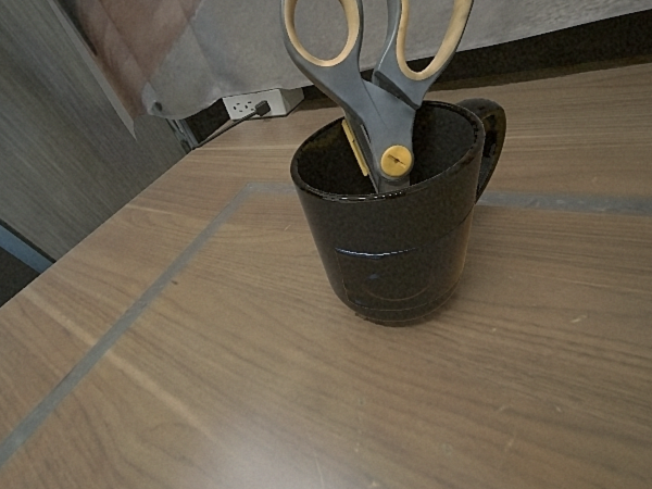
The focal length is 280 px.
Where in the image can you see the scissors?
(392, 95)

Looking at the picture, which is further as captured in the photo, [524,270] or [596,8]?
[596,8]

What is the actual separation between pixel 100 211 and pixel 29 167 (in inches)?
12.33

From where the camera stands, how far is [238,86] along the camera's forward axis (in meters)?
0.508

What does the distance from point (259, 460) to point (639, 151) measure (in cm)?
36.1

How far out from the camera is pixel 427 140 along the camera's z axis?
17.8cm

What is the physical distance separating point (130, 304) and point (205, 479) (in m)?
0.187

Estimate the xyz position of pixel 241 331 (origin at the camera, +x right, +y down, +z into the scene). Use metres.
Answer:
(-0.069, 0.069, 0.214)

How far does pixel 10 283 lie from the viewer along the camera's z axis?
1.022 m

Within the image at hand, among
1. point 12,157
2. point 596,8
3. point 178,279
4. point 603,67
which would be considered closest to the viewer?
point 178,279

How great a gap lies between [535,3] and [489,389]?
37.6 cm

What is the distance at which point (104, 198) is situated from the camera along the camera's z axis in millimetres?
1335

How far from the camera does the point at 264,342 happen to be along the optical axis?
204 mm

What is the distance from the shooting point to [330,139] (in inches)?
7.11

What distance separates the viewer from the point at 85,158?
1.241 metres

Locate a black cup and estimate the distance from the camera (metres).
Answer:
(390, 277), 0.149 metres

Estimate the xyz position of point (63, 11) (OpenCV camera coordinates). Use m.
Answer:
(-0.536, -0.470, 0.535)

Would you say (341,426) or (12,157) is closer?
(341,426)

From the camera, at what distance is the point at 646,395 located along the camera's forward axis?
147 millimetres
